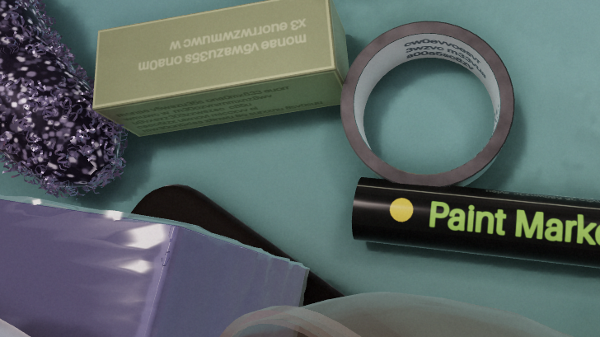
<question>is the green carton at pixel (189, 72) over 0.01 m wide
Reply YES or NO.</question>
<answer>YES</answer>
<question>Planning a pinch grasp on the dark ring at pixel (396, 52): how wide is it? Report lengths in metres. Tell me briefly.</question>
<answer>Something like 0.039 m.</answer>
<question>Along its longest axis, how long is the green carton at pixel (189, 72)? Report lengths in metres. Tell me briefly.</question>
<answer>Around 0.059 m long.</answer>
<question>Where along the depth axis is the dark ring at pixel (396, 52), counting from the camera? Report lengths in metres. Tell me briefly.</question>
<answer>About 0.132 m from the camera.</answer>
